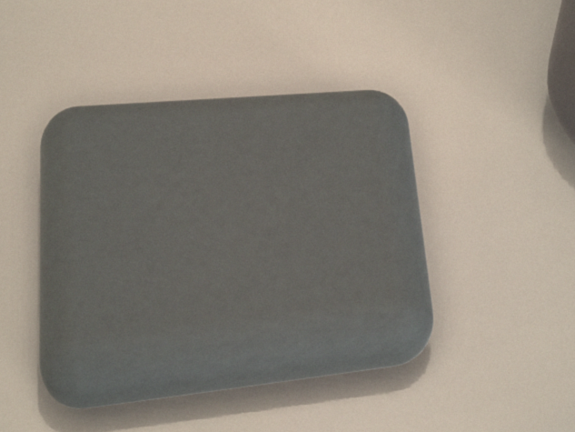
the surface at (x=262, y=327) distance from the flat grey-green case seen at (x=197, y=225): 4 centimetres
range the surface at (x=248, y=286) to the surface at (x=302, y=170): 5 centimetres
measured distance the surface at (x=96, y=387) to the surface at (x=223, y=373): 4 centimetres
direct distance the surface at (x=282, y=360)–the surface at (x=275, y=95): 10 centimetres
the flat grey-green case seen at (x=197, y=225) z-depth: 54 centimetres
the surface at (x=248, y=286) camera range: 52 centimetres
